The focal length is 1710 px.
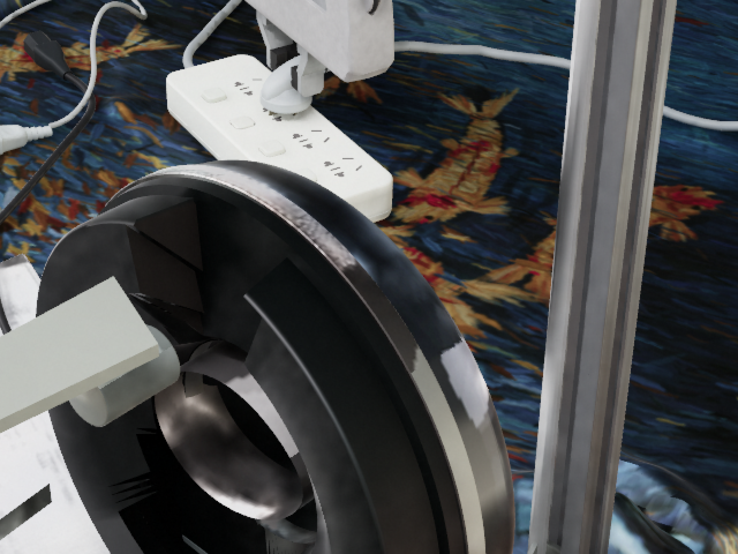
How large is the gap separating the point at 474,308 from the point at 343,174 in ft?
0.46

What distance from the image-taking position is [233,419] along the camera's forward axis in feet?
2.61

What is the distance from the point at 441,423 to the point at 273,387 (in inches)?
2.54

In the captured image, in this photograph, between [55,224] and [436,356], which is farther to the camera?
[55,224]

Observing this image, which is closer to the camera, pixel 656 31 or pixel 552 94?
pixel 656 31

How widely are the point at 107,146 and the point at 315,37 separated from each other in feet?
0.64

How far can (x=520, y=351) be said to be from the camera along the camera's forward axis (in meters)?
1.02

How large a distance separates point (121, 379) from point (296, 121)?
1.706ft

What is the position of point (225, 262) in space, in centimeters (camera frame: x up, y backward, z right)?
(0.6, -69.2, -5.8)

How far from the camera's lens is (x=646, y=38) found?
0.68 meters

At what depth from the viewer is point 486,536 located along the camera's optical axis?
2.179 ft

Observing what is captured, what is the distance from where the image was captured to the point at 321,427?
0.63 meters

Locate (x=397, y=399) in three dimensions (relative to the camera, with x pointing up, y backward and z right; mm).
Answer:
(-46, -639, 11)

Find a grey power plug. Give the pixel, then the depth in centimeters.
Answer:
(288, 97), 117.6 centimeters

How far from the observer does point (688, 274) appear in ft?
3.59

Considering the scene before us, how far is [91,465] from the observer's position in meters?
0.79

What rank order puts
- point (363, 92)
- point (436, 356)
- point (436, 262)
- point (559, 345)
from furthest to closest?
point (363, 92), point (436, 262), point (559, 345), point (436, 356)

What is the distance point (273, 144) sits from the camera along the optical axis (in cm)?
115.3
